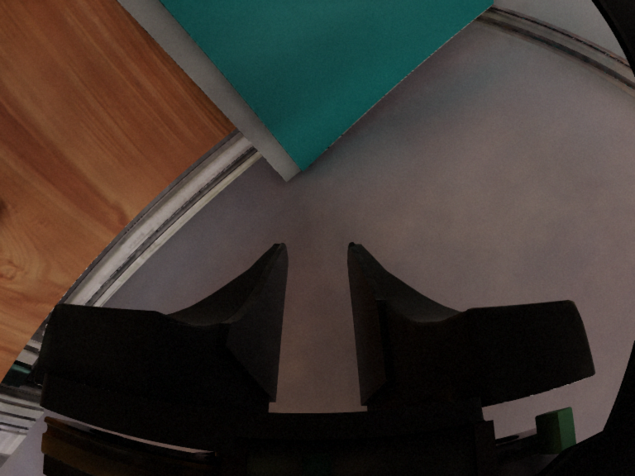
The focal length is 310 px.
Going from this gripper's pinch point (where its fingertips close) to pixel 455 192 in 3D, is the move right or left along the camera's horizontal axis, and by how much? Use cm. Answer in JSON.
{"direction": "right", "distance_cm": 10.0}

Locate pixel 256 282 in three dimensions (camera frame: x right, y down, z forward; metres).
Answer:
(-0.020, 0.014, 0.099)

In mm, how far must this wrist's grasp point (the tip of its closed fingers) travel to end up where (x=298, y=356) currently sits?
89

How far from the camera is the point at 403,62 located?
0.817 ft

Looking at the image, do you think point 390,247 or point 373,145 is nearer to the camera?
point 390,247

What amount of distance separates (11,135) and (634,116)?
0.506 meters

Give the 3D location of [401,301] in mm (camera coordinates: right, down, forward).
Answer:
(23, 17, 83)

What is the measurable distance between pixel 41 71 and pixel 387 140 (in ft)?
0.836

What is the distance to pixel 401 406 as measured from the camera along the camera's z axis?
0.214 feet

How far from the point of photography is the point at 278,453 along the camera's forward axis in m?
0.028

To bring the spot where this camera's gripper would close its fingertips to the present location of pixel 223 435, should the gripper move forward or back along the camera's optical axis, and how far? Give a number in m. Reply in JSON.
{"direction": "back", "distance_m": 0.117}

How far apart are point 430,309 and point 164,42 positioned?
0.595 ft

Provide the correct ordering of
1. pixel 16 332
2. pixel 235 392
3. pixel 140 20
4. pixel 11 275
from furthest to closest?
pixel 16 332 > pixel 11 275 > pixel 140 20 > pixel 235 392

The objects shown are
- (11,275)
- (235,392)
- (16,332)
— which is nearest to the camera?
(235,392)

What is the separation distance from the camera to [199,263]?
0.253m

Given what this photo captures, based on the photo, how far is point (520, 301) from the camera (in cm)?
16.4

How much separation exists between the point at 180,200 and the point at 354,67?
0.616ft

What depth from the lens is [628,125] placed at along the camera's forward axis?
18.5cm

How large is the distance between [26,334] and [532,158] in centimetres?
44.3

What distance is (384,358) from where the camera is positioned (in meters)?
0.075

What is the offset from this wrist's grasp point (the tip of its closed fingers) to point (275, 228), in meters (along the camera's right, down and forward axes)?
(-0.033, -0.009, 0.101)

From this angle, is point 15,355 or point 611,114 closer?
point 15,355

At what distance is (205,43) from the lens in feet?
0.487

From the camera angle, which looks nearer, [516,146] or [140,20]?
[140,20]

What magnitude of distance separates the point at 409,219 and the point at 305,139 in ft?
0.338

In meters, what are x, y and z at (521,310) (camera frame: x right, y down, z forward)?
(0.028, 0.010, 0.036)

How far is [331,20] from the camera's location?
0.603 ft
